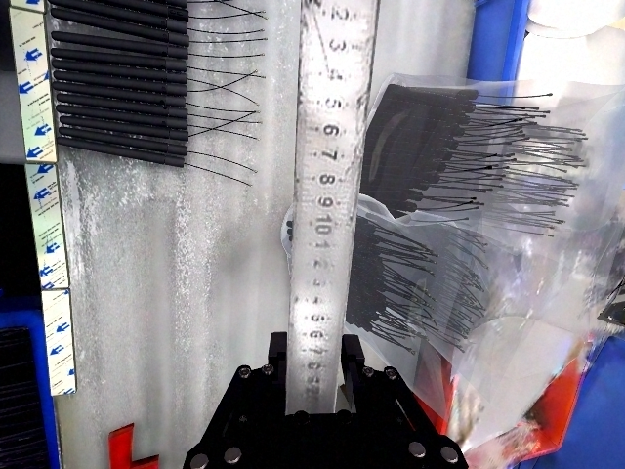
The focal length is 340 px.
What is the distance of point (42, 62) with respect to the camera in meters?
0.271

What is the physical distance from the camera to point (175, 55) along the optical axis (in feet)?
0.980

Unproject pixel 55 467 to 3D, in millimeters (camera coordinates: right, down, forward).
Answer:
(-325, 294, 427)

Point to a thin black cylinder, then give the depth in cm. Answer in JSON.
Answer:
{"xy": [138, 143], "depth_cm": 30.6}

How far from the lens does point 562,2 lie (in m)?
0.336

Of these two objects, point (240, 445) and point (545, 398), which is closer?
point (240, 445)

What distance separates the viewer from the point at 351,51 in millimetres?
127

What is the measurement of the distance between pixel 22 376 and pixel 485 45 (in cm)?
69.8

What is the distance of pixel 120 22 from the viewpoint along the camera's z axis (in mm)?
279

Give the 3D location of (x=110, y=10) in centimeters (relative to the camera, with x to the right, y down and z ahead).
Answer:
(-16.4, -18.2, 27.5)

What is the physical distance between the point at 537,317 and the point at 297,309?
44.1 cm

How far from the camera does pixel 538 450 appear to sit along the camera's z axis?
573 mm

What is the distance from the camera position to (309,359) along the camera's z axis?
179 millimetres

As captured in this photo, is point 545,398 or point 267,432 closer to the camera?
point 267,432

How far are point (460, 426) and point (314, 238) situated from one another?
0.470 meters

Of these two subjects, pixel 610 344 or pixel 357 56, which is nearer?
pixel 357 56

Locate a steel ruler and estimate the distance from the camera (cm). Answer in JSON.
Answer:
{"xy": [322, 232], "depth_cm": 15.3}

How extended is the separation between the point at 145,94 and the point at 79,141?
69 millimetres

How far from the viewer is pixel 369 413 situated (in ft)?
0.436
